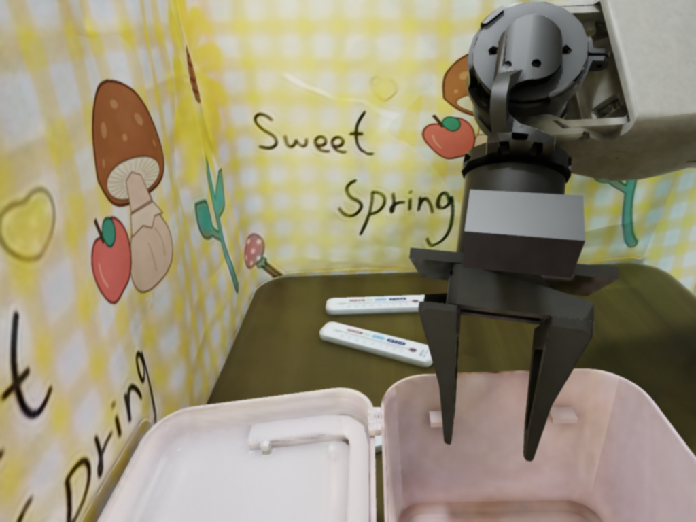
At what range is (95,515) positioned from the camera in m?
0.280

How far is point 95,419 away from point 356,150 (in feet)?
1.407

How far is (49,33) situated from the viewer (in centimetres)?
20.9

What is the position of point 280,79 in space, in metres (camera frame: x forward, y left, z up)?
(0.571, 0.082, 0.221)

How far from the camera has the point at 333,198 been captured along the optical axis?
0.640m

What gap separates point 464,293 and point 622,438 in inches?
6.59

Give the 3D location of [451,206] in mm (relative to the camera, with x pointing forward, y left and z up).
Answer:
(626, -138, 72)

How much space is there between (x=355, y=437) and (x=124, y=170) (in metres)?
0.226

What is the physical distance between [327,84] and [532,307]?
414 millimetres

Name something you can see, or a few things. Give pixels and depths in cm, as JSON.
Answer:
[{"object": "white thermometer", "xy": [394, 349], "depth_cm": 53.4}]

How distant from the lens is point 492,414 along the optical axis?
12.76 inches

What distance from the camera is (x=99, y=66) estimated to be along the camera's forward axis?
268 millimetres

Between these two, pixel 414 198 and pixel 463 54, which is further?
pixel 414 198

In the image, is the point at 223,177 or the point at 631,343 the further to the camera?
the point at 223,177

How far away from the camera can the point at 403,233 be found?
660 mm

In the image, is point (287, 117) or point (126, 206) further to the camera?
point (287, 117)

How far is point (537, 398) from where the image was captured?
0.238m

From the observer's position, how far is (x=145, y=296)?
349 mm
